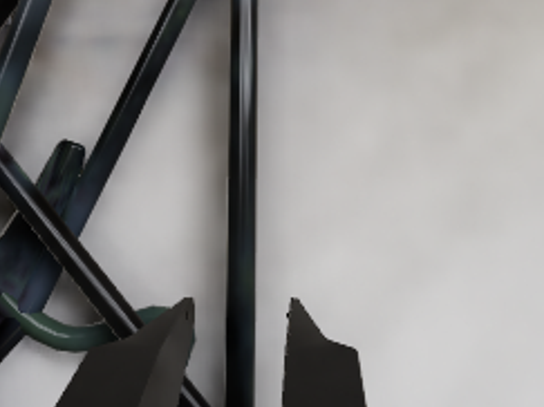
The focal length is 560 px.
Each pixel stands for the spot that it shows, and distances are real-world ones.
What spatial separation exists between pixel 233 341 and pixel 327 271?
35 mm

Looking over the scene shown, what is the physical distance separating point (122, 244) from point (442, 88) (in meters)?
0.099

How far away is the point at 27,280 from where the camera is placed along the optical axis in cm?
15.2

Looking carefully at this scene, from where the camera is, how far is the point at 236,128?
13.7cm

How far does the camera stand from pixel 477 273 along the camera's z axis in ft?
0.481

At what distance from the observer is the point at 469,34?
0.157 meters

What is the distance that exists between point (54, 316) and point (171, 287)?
1.28 inches

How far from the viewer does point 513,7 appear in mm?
158

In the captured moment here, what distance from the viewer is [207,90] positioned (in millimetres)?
161

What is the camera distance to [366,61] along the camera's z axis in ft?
0.520

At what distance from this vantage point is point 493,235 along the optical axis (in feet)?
0.484

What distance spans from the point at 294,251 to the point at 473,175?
53 millimetres

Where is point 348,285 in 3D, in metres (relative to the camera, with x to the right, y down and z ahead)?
(0.021, 0.022, 0.149)

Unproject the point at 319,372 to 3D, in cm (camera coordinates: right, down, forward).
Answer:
(0.8, 2.7, 8.9)

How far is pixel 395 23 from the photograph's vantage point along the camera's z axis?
6.29 inches

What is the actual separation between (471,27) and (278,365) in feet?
0.357

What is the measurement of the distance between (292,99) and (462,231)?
6.0cm

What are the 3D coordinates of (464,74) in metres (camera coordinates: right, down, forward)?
(0.055, -0.036, 0.155)
